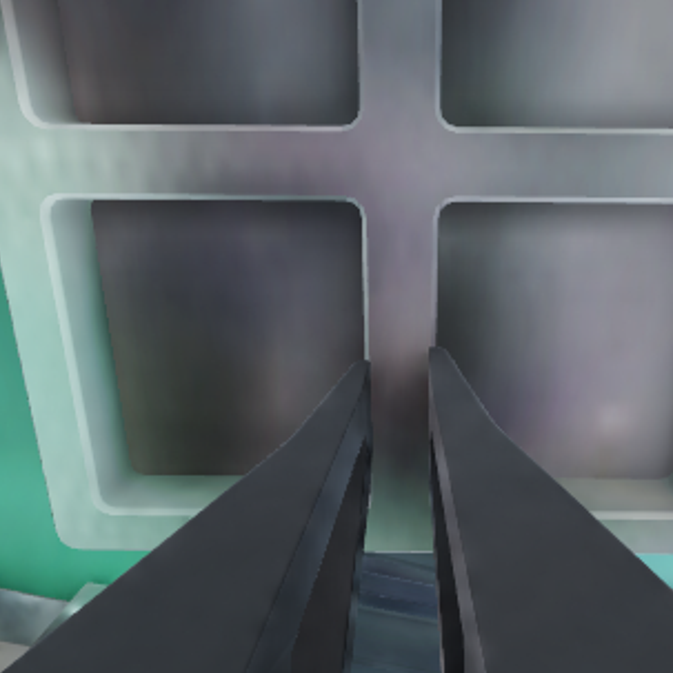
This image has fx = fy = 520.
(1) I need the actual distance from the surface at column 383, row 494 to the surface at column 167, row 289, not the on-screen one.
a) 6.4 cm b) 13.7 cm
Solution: a
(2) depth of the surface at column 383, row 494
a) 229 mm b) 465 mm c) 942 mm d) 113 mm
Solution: d
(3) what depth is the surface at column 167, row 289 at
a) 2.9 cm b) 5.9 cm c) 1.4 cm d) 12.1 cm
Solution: d
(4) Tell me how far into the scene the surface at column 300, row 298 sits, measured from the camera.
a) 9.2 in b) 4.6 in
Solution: b
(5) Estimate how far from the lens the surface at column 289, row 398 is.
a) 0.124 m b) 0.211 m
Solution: a
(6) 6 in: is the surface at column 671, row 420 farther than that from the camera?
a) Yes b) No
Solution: b
